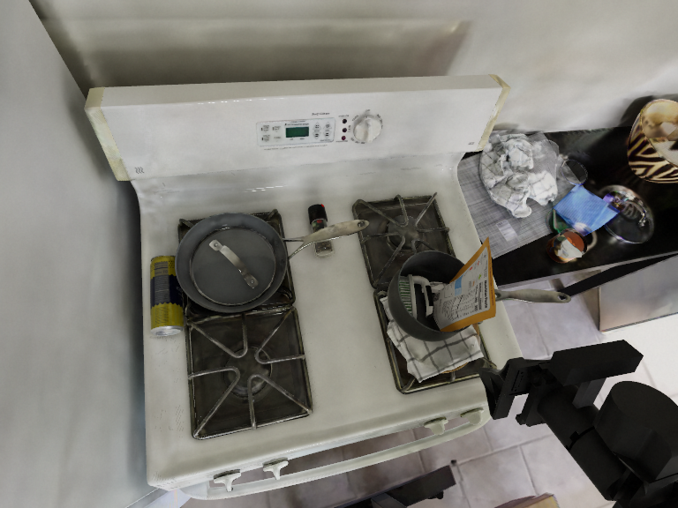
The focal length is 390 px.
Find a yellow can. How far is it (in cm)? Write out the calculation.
Location: (169, 311)
Edge pixels: (167, 255), (167, 334)
Size in the image = 334 − 255 = 79 px
Physical size ≈ 15.2 cm
Depth = focal length × physical size / size in the image = 390 × 15.2 / 79 = 75.0 cm
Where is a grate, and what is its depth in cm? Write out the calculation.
Location: (207, 436)
Edge pixels: (188, 380), (307, 363)
Size in the image = √((307 − 188)² + (380 − 363)²) = 120 px
Physical size ≈ 22.2 cm
Depth = focal length × physical size / size in the image = 390 × 22.2 / 120 = 72.2 cm
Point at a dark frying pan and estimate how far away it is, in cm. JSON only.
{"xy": [329, 231], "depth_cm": 76.1}
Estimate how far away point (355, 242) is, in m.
0.892
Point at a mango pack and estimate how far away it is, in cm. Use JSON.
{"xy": [449, 307], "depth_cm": 71.4}
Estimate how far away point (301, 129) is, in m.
0.723
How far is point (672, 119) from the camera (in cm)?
132.2
